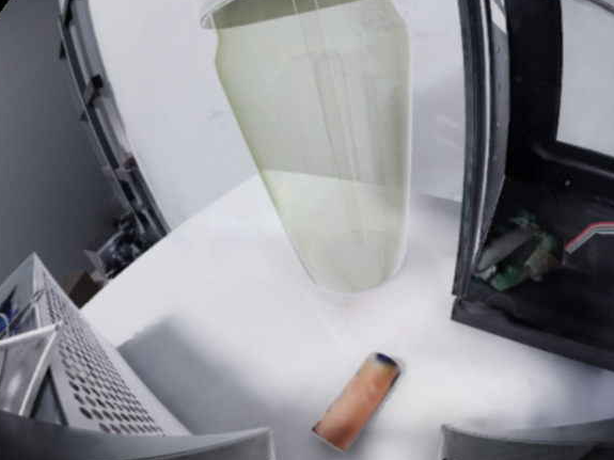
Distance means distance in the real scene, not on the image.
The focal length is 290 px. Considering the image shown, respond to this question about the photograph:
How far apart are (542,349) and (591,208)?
0.506 ft

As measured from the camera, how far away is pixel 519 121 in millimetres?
180

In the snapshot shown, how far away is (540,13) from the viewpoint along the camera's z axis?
11.7 cm

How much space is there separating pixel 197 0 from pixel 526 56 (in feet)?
0.733

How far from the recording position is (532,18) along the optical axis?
0.410 feet

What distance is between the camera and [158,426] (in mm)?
82

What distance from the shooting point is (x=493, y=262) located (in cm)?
14.4

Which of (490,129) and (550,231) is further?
(550,231)

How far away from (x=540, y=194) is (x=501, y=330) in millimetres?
151

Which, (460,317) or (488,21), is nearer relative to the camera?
(488,21)

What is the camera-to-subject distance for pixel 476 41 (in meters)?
0.060

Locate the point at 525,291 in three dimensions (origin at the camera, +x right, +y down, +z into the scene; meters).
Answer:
(0.117, 0.032, 0.120)

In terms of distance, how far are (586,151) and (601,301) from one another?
0.438 feet

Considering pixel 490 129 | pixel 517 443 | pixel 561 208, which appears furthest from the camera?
pixel 561 208

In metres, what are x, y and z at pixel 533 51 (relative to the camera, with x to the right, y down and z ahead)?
(0.165, -0.143, 0.140)

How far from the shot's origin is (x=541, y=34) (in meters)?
0.127

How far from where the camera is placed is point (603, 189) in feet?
0.482

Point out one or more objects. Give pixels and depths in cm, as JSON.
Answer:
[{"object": "clear water bottle", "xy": [333, 32], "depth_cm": 7.5}, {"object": "small circuit board", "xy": [512, 270], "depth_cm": 13.1}, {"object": "orange cylinder", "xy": [355, 411], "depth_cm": 9.5}]
